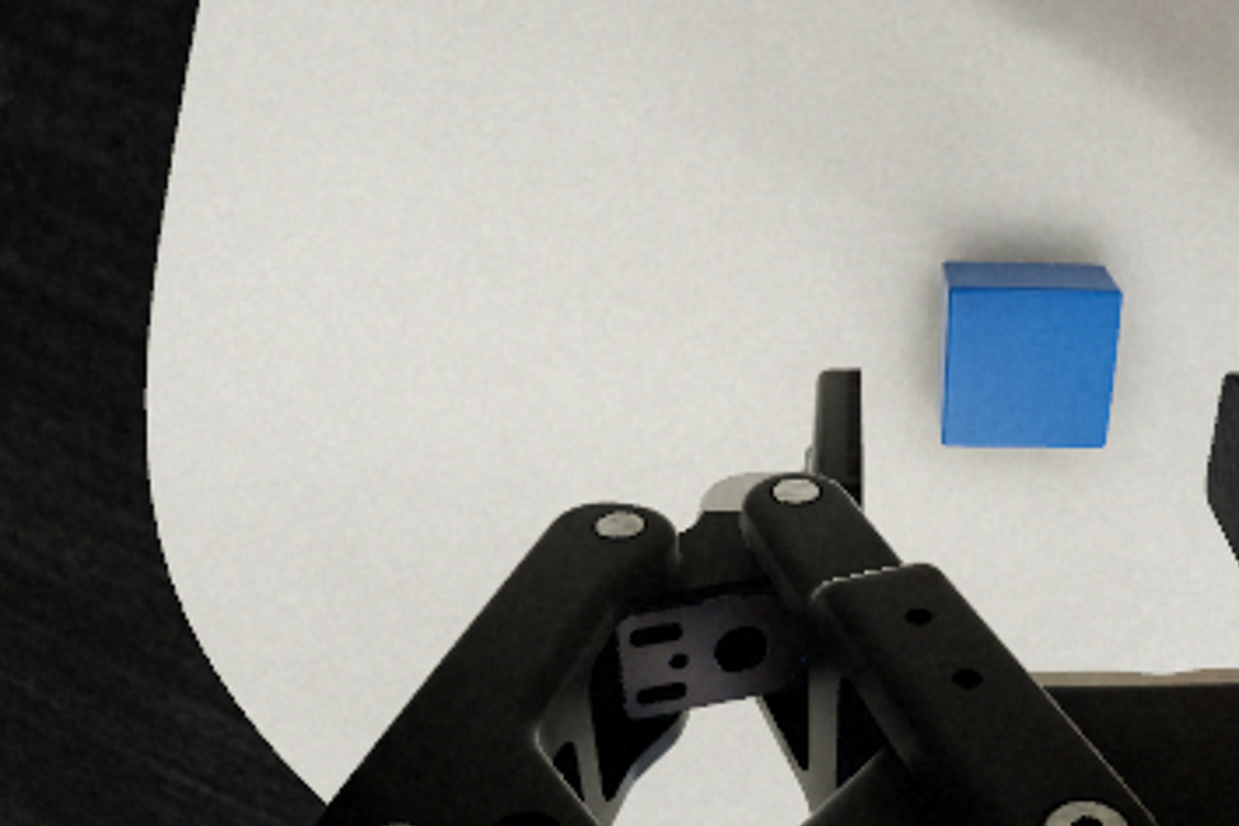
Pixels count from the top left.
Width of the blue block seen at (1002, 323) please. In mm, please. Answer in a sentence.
Side to side, the width of the blue block seen at (1002, 323) is about 30 mm.
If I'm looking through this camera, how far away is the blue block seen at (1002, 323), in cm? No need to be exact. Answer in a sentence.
In camera coordinates, the blue block seen at (1002, 323) has a depth of 18 cm.
